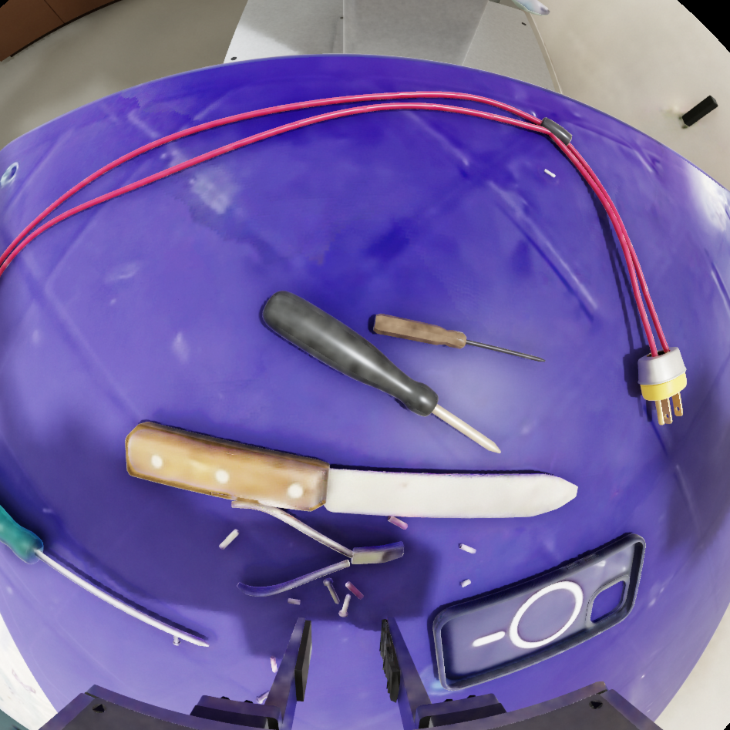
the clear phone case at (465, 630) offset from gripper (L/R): right: 0.071m
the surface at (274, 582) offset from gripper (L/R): left: 0.038m
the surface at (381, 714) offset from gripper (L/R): right: 0.026m
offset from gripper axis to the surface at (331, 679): left: 0.009m and down: 0.053m
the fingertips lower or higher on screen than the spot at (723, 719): higher
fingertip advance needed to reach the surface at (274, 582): 0.008m
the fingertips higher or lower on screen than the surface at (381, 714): higher
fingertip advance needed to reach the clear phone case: 0.013m
